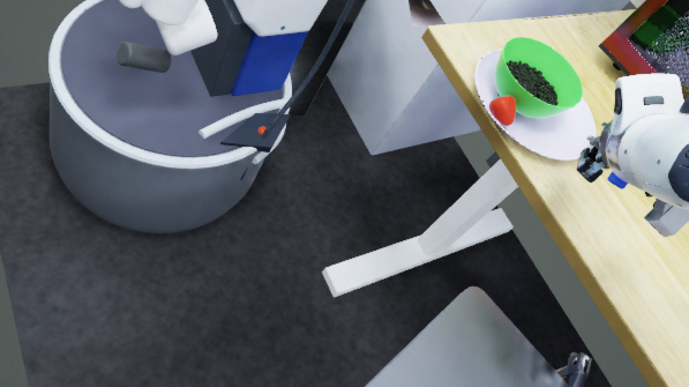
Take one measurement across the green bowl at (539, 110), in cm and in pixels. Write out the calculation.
Real span ~ 15.5 cm
Edges: (503, 48), (565, 110)
Apparent span = sqrt((565 - 503)**2 + (110 - 48)**2) = 88 px
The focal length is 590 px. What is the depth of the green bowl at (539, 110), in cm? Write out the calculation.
Distance from the camera = focal length * real span / apparent span = 590 * 15.5 / 88 = 103.9 cm
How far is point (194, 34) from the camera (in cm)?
110.5
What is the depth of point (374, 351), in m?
1.549
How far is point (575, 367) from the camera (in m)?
0.776
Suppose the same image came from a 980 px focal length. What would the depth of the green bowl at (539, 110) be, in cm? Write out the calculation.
Distance from the camera = focal length * real span / apparent span = 980 * 15.5 / 88 = 172.6 cm
